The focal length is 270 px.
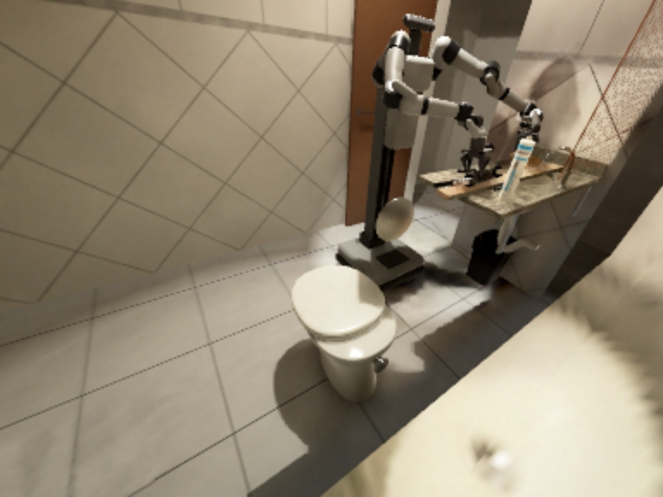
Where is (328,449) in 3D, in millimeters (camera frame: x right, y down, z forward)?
(1, 816, 1086)

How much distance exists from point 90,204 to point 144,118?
1.847 feet

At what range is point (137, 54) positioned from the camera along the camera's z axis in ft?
4.683

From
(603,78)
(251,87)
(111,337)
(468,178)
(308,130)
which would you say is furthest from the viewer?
(308,130)

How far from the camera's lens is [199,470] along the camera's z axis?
106.9 centimetres

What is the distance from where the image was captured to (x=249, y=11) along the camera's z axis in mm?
1510

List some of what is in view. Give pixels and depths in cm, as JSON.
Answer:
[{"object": "toilet cover", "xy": [344, 311], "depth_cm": 113.2}]

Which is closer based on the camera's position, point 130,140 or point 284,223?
point 130,140

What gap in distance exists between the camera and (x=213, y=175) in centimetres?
185.7

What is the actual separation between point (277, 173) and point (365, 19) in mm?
1157

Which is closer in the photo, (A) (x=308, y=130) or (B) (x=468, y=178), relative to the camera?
(B) (x=468, y=178)

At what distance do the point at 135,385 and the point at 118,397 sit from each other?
2.56 inches

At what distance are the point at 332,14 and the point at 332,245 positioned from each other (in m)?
1.569

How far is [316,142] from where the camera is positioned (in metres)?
2.058

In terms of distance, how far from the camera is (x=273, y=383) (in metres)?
1.324

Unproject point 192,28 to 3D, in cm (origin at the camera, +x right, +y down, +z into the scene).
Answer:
(-68.1, -111.2, 145.7)

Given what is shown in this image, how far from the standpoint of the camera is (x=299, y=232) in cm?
241.2

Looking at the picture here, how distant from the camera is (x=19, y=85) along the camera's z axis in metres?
1.337
